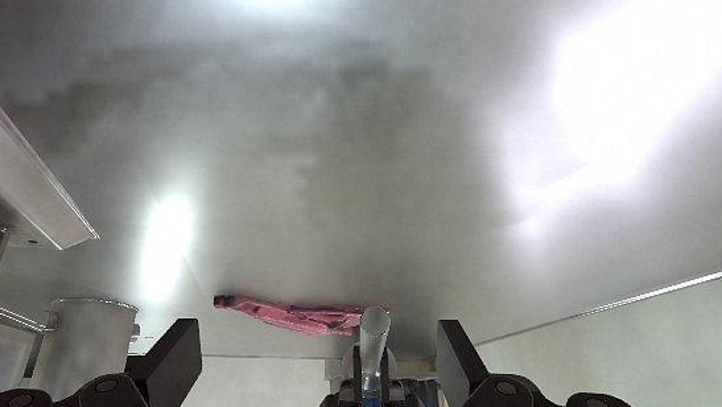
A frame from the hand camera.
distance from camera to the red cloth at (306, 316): 737 mm
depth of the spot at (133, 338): 735 mm
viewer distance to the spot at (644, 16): 211 mm
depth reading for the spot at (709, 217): 429 mm
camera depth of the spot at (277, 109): 259 mm
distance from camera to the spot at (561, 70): 241 mm
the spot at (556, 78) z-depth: 246 mm
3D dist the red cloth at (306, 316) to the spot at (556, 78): 603 mm
